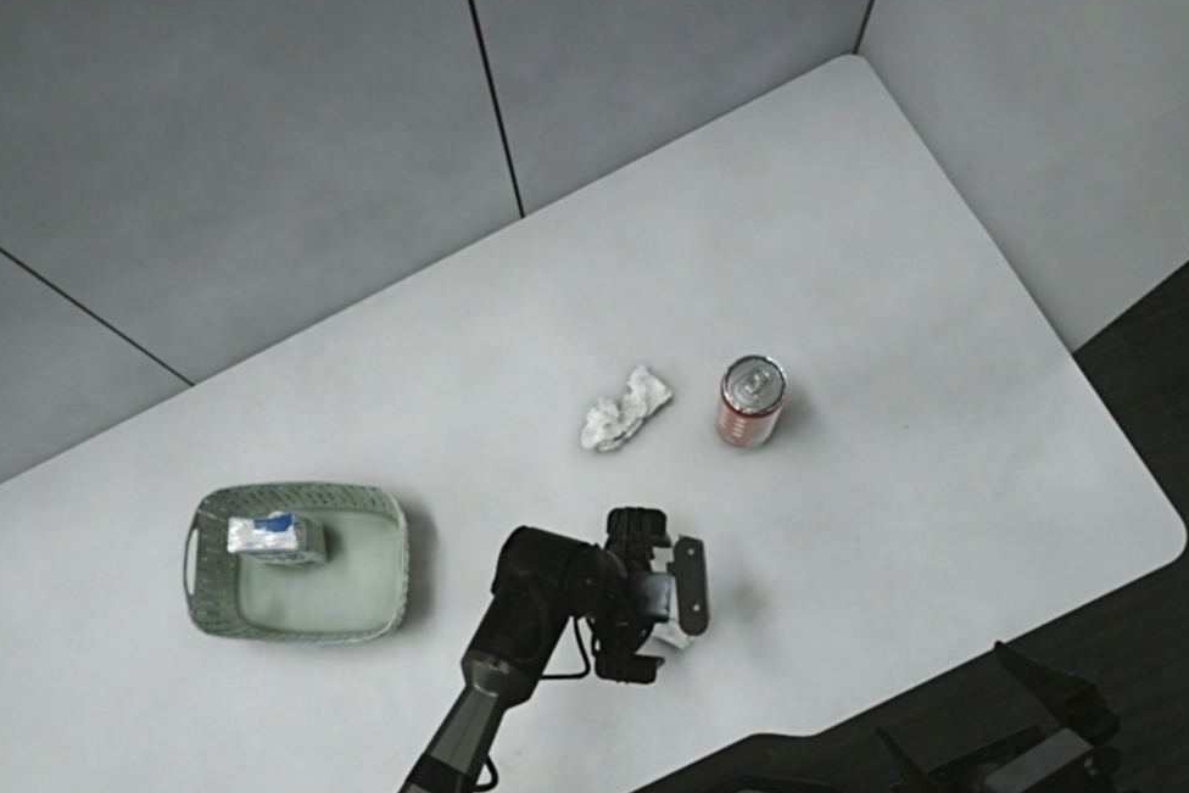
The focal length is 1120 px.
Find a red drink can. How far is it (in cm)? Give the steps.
Position in the image: (758, 392)
Edges: (718, 391), (779, 411)
Span in the image = sqrt((779 - 718)^2 + (411 - 391)^2) = 64 px
Actual span ≈ 5.5 cm
Depth = focal length * actual span / span in the image = 1120 * 5.5 / 64 = 96.2 cm
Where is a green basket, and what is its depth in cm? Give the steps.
Position in the image: (359, 606)
Edges: (294, 480), (294, 645)
Span in the image = 645 - 480 = 165 px
Actual span ≈ 16.7 cm
Depth = focal length * actual span / span in the image = 1120 * 16.7 / 165 = 113.4 cm
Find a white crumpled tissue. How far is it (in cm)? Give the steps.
Position in the image: (624, 423)
Edges: (583, 445), (655, 377)
Span in the image = sqrt((655 - 583)^2 + (445 - 377)^2) = 99 px
Actual span ≈ 10.1 cm
Depth = focal length * actual span / span in the image = 1120 * 10.1 / 99 = 114.3 cm
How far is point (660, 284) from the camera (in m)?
1.17
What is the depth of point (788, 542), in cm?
108.4
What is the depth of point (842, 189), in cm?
115.8
